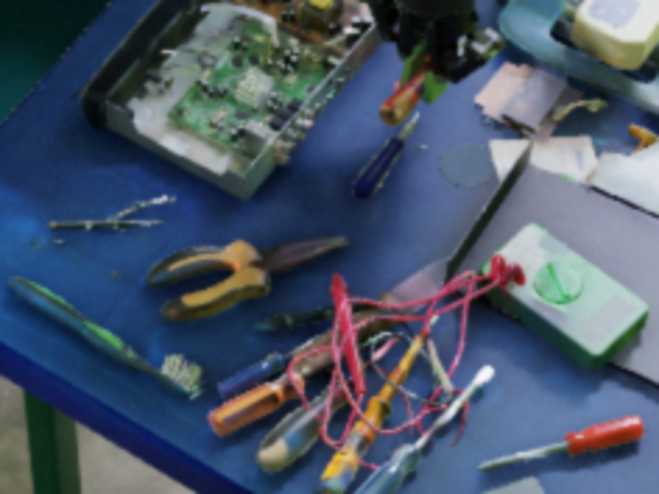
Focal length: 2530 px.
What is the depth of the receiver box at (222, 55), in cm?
231.5
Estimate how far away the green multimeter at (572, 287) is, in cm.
218.5
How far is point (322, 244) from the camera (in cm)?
213.1
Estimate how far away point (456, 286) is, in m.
2.070
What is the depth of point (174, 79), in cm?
223.6
